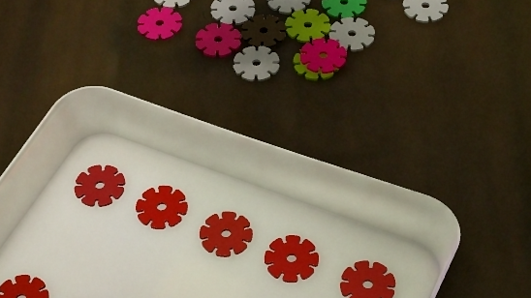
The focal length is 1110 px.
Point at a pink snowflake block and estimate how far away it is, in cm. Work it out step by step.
Pixel: (234, 37)
Opposite edges: (202, 40), (239, 40)
Span in the image = 239 - 202 = 37 px
True span: about 2.6 cm
Depth = focal length * true span / span in the image = 1110 * 2.6 / 37 = 78.0 cm
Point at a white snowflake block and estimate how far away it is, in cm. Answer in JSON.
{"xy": [359, 25], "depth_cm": 78.4}
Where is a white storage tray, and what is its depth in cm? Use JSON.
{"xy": [418, 235], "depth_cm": 65.7}
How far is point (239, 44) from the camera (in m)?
0.778
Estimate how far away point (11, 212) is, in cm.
67.4
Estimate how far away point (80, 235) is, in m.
0.676
